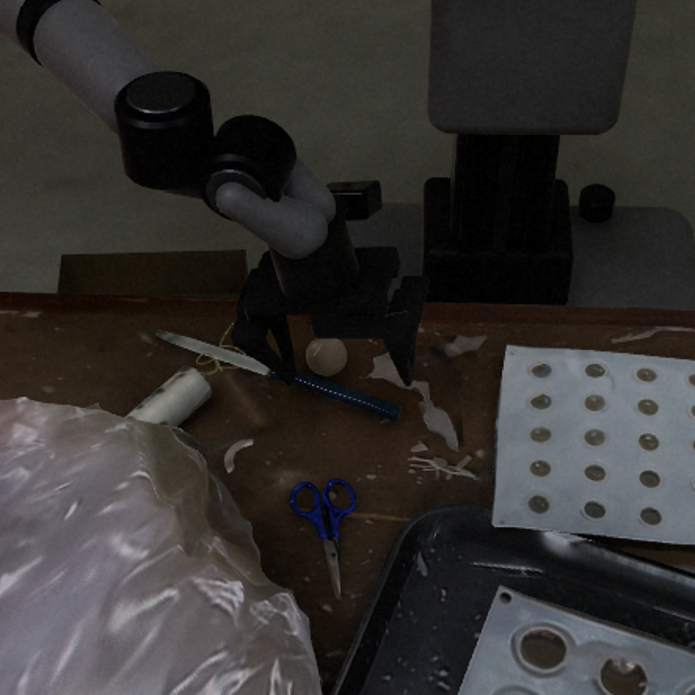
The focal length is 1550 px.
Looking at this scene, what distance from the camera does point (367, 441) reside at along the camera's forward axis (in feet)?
4.152

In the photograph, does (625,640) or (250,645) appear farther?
(625,640)

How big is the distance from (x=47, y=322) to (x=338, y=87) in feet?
3.480

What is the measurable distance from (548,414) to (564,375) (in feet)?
0.143

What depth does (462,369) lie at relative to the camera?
1318 millimetres

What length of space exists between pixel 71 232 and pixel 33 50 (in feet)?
3.301

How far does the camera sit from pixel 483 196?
5.324ft

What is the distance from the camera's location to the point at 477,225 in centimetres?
165.3

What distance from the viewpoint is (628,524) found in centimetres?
118.7

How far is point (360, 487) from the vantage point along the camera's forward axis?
1.235 m

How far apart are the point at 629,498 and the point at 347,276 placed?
299 millimetres

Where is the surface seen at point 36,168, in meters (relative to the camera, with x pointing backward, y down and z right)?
(-2.201, -0.257, -0.446)

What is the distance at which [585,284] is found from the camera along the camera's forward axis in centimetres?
175.2

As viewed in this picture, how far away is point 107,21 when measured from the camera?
1088mm

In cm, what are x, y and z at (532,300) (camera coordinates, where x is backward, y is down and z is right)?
(-171.2, -5.1, 20.1)

